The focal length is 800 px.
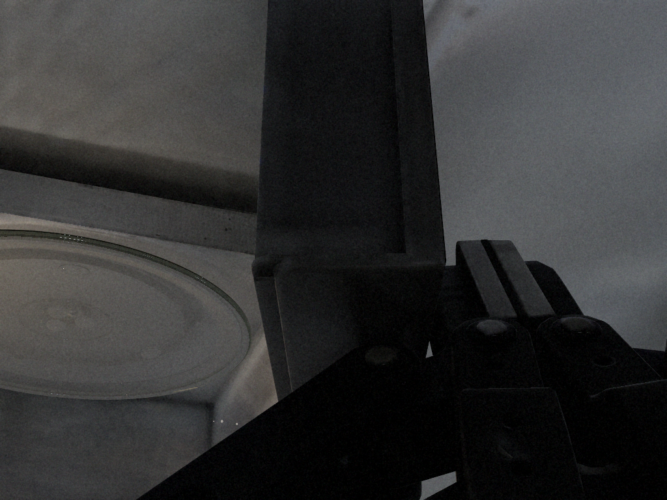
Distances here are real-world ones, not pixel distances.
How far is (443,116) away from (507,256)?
1.057 feet

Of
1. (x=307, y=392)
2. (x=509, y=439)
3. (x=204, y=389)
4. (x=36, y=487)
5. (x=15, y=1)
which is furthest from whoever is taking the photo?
(x=204, y=389)

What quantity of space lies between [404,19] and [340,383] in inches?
2.29

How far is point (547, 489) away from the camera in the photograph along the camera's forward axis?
8.4cm

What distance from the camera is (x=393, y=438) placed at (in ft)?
0.39

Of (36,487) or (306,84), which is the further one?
(36,487)

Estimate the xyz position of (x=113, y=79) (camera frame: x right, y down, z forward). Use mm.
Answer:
(-120, -93, 438)

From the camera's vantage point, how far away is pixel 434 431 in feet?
0.39

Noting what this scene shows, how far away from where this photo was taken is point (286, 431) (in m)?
0.10

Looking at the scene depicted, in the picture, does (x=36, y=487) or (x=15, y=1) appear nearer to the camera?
(x=15, y=1)

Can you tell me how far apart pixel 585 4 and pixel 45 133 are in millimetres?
310

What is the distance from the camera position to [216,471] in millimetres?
98

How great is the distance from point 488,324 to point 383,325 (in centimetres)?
1.7

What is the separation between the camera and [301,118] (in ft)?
0.40

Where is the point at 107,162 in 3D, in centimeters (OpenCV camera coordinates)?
(-14.1, -5.5, 50.2)

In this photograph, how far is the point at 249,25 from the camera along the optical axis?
1.330ft

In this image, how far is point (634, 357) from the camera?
11.6cm
